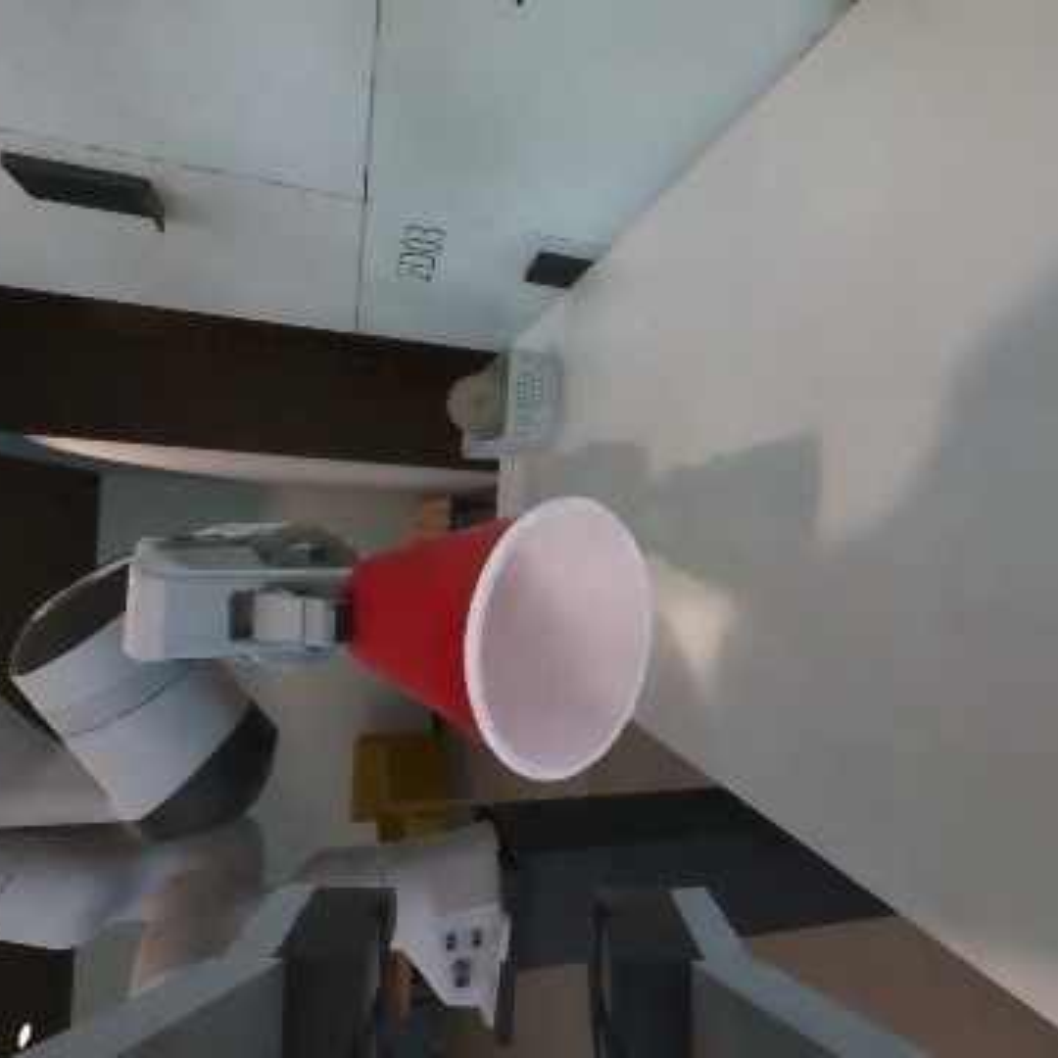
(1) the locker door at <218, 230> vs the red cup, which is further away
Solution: The locker door
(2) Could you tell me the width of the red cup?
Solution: Around 4.0 in
